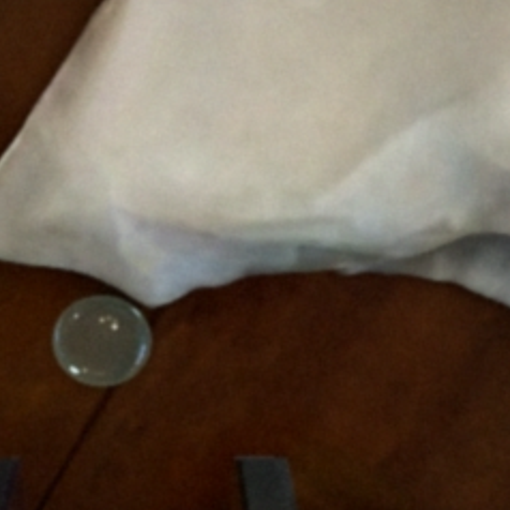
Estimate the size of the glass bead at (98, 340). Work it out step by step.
Real size ~ 2.0 cm
Opposite edges: (54, 340), (152, 340)
Apparent size = 152 - 54 = 98 px
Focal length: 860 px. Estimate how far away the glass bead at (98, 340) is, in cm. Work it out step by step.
Distance from the camera = focal length * real size / apparent size = 860 * 2.0 / 98 = 17.6 cm
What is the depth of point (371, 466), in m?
0.194
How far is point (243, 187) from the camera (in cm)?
14.1
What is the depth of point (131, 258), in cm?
16.2
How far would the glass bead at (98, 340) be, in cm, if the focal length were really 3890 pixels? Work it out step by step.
Distance from the camera = focal length * real size / apparent size = 3890 * 2.0 / 98 = 79.4 cm
